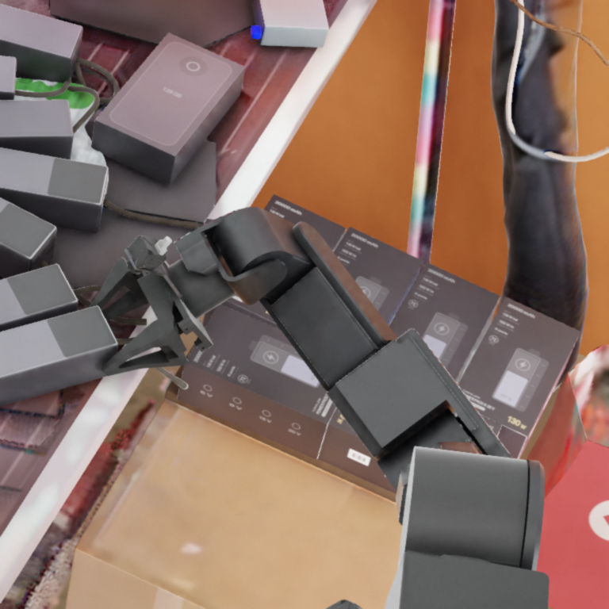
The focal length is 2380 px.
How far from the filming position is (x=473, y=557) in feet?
6.056

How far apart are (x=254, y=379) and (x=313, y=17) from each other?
0.450m

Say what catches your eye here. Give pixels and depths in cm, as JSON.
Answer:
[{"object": "rainbow striped pole", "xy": [445, 21], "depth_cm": 293.7}]

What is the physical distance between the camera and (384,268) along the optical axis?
2930 millimetres

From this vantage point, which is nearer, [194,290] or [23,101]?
[194,290]

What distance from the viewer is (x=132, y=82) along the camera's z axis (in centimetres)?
247.3

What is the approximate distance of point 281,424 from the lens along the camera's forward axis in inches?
110.41

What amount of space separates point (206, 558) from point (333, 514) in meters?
0.167

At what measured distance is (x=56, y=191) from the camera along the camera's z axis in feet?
7.738

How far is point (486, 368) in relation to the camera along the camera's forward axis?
2.859 meters

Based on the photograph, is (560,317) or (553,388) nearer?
(553,388)

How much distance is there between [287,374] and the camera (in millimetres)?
2804

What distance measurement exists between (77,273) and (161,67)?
10.40 inches

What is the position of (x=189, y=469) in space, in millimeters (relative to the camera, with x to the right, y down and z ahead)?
(-135, 195, 2811)

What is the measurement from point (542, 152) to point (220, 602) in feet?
2.568

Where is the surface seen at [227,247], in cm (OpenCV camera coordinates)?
(-7.3, -5.4, 226.0)

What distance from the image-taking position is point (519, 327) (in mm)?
2907

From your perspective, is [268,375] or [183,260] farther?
[268,375]
